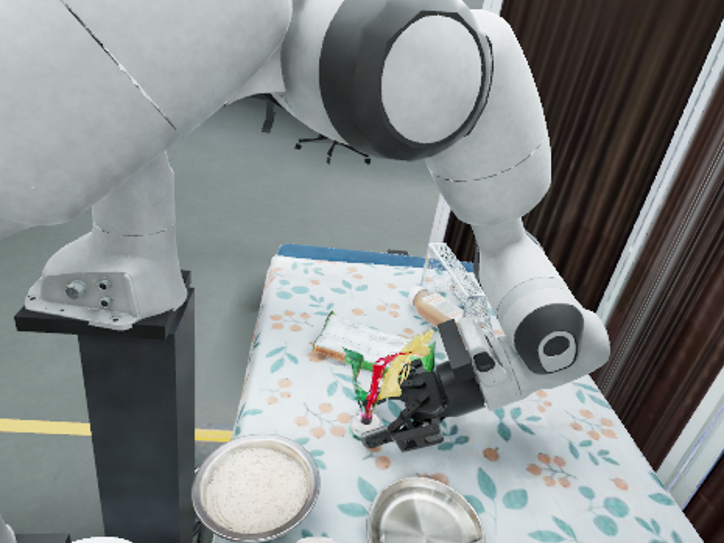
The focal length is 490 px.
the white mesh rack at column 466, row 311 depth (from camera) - 832mm
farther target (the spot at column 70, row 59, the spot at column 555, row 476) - the spot at column 555, row 476
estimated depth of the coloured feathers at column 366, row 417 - 676mm
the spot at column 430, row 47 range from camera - 248mm
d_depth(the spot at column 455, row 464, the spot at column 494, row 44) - 321mm
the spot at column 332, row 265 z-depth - 1082mm
